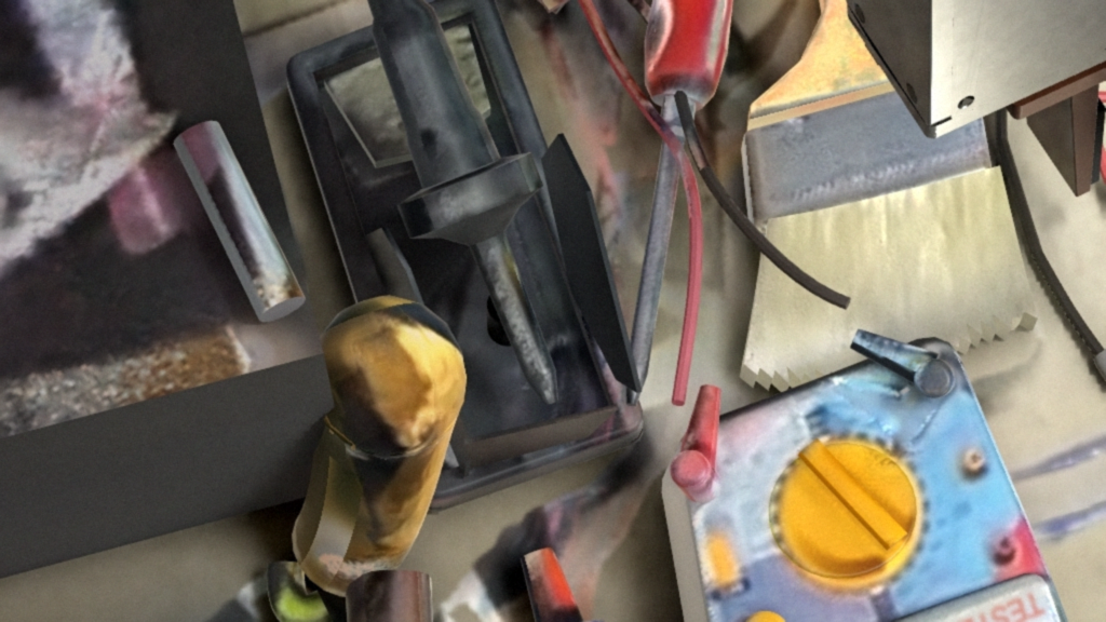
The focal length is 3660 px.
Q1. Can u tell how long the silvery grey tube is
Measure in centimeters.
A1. approx. 5.4 centimetres

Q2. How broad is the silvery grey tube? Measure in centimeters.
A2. approx. 1.3 centimetres

